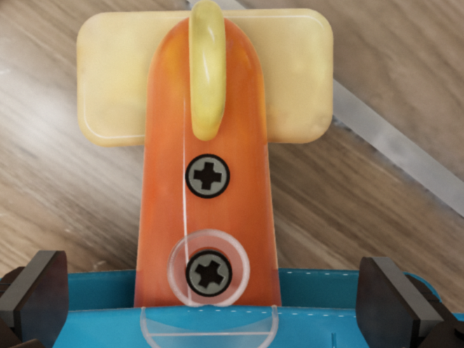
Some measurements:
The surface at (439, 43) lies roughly 22 centimeters from the fingertips.
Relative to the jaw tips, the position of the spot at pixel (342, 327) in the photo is lower.
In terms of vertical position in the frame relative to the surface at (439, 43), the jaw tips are further down.
